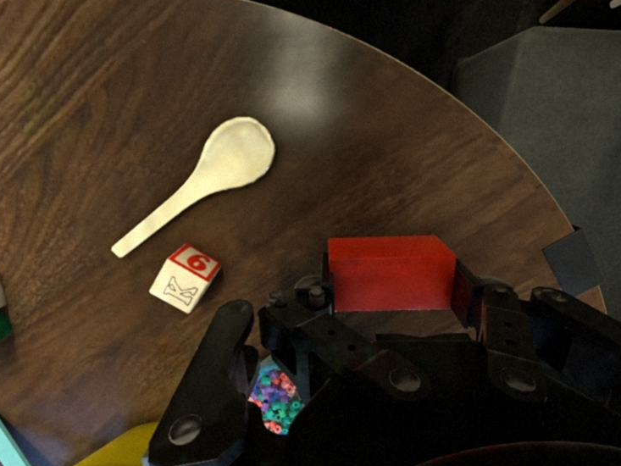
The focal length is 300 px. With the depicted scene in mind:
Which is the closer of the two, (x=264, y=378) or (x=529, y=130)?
(x=264, y=378)

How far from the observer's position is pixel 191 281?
198 mm

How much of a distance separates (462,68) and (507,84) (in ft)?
0.903

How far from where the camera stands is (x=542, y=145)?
688 millimetres

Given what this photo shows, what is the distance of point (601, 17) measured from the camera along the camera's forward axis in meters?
0.955

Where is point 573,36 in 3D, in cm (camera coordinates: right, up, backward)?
(53.9, 40.2, -62.1)

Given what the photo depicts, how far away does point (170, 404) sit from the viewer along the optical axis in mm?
75

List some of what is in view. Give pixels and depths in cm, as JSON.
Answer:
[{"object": "red rectangular block", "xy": [383, 275], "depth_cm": 14.5}, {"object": "cream spoon", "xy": [252, 147], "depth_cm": 19.4}]

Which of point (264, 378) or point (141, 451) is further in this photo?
point (141, 451)

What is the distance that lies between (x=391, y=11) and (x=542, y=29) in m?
0.498

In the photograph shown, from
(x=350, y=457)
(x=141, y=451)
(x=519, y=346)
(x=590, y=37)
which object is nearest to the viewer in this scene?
(x=350, y=457)

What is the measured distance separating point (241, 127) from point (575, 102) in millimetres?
808

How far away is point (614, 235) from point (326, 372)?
99.5 centimetres

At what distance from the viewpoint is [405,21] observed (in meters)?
0.979

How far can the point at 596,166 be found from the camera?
698 millimetres

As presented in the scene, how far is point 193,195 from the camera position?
0.663 feet

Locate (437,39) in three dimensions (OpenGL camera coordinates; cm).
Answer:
(41.2, 62.7, -99.1)

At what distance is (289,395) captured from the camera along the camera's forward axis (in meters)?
0.206
